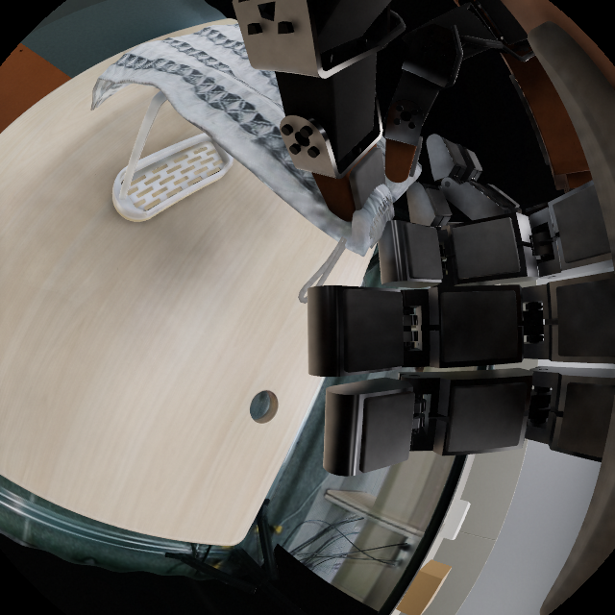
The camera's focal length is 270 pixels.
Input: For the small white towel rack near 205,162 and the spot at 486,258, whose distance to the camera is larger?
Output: the small white towel rack near 205,162
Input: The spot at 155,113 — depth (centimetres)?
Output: 11.3 cm
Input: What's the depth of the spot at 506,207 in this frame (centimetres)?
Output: 16.2 cm
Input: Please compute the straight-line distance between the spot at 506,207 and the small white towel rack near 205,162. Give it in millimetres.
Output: 347 mm
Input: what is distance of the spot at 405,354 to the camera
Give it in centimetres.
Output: 10.1 cm
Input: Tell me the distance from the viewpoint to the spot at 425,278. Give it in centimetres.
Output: 11.5 cm
